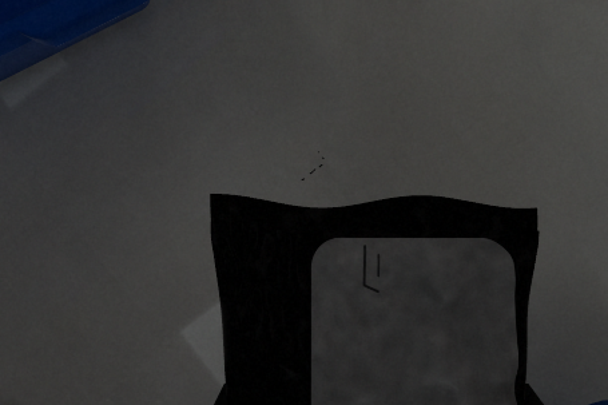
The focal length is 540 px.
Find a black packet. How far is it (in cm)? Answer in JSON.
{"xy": [392, 310], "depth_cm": 12.9}
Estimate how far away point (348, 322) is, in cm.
12.7
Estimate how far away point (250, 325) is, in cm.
12.8
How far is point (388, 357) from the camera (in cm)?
12.8
